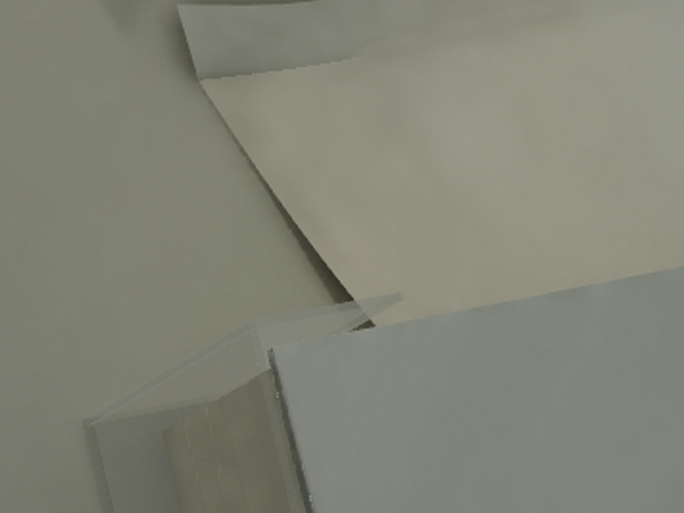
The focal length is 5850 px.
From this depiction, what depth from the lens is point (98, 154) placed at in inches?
76.13

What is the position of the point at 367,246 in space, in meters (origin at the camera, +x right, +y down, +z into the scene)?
(0.009, -0.003, 1.954)

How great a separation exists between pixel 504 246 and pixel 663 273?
0.588 ft

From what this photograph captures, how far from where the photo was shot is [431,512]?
69.30 inches

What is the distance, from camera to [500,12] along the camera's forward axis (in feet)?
6.528

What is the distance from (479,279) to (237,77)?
0.106 metres

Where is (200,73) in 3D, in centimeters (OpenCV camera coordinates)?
(-4.7, -6.1, 194.9)

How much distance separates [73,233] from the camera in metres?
1.925

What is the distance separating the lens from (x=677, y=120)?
2005 mm

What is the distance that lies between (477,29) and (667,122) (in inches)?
2.92

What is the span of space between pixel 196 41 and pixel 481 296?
129mm

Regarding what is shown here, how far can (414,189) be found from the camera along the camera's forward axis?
6.453 ft

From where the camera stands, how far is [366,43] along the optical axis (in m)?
1.971

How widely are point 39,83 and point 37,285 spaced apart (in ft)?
0.224

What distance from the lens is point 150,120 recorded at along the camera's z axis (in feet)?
6.373

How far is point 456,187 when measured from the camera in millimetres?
1972

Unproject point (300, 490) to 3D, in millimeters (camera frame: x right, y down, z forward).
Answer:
(-12, 70, 1757)

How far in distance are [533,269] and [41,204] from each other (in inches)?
6.79
